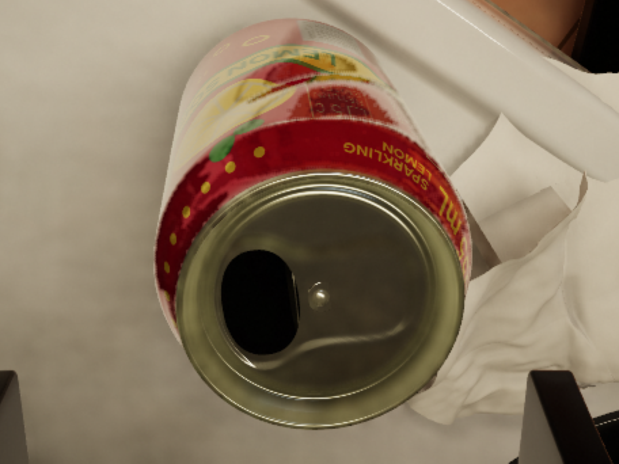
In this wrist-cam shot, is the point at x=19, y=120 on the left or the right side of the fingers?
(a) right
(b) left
b
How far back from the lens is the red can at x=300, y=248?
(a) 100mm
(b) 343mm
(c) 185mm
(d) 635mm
c
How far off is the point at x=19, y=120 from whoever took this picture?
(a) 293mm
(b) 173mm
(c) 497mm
a
